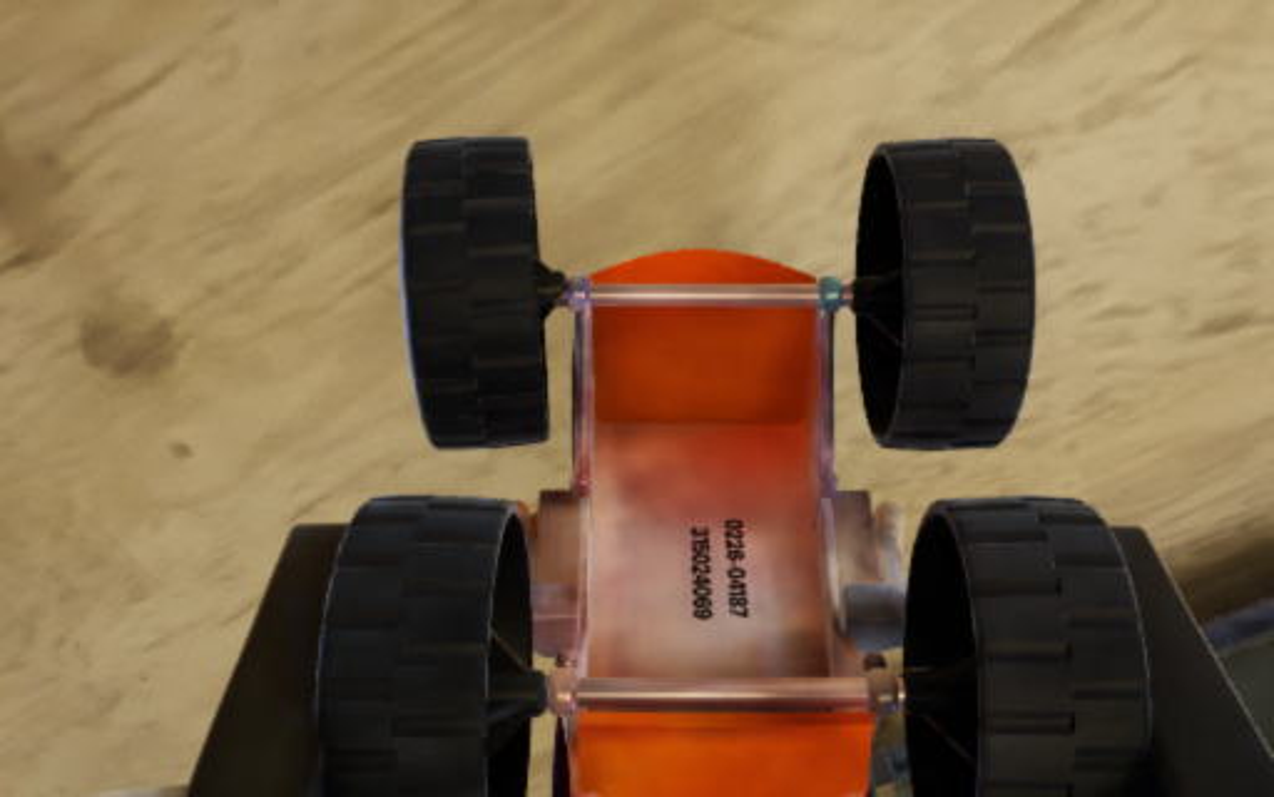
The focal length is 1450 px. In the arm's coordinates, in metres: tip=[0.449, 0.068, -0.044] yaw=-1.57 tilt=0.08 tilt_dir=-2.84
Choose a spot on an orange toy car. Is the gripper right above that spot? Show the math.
Orange toy car: pixel (692, 377)
Where the gripper would land: (692, 422)
Error right in the picture ≈ 0.000 m
Error up in the picture ≈ 0.005 m
Picture right, in the arm's axes = (cos(yaw), sin(yaw)) = (cos(-1.57), sin(-1.57)) = (0.001, -1.000)
Picture up, in the arm's axes = (-sin(yaw), cos(yaw)) = (1.000, 0.001)
Move = error right × picture right + error up × picture up = 0.000 × (0.001, -1.000) + 0.005 × (1.000, 0.001) = (0.005, 0.000) m
New position = tip + move = (0.449, 0.068) + (0.005, 0.000) = (0.454, 0.068) m
Distance to move = √(0.005² + 0.000²) = 0.005 m
Lined up (within 0.02 m)? 0.005 < 0.02, so yes
